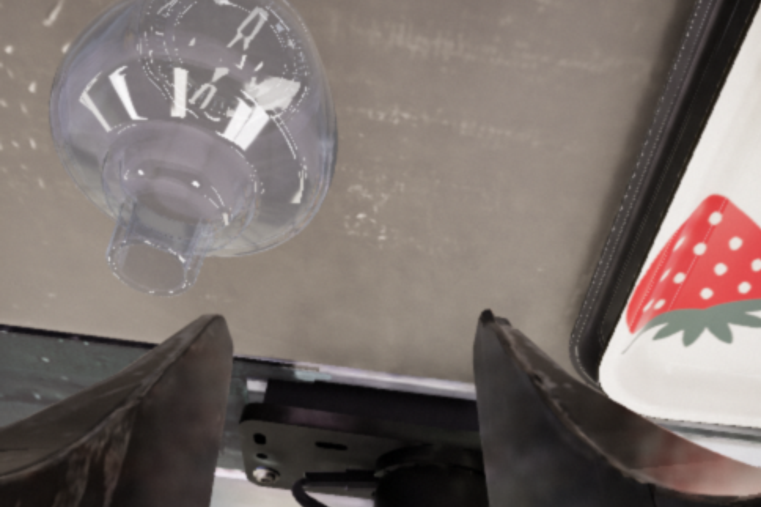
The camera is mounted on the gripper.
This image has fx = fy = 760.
### Tell me the sideways distance I'd have to cover to line up with the clear container. A rough figure will do.
Left by 4 centimetres.

### How far am I from the spot at pixel [10, 131], measured at the fingertips? A rough figure will do.
19 centimetres.

### Tell me whether the spot at pixel [669, 48] sits left of the fingers.
No.

